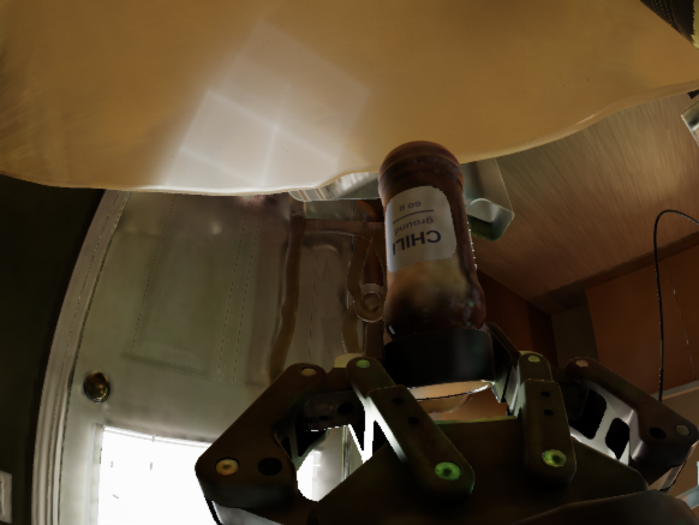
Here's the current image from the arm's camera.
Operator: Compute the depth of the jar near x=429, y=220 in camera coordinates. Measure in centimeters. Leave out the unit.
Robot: 15
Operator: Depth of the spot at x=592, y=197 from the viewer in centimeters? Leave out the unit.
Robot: 140
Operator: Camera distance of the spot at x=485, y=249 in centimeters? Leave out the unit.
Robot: 185
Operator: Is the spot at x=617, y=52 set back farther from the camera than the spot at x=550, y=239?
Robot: no
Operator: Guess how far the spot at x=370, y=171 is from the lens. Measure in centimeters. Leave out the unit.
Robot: 31
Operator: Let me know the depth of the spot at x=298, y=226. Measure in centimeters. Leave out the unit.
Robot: 87
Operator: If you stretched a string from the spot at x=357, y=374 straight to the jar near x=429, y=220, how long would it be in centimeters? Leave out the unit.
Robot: 7
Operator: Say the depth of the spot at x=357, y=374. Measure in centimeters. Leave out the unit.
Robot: 11
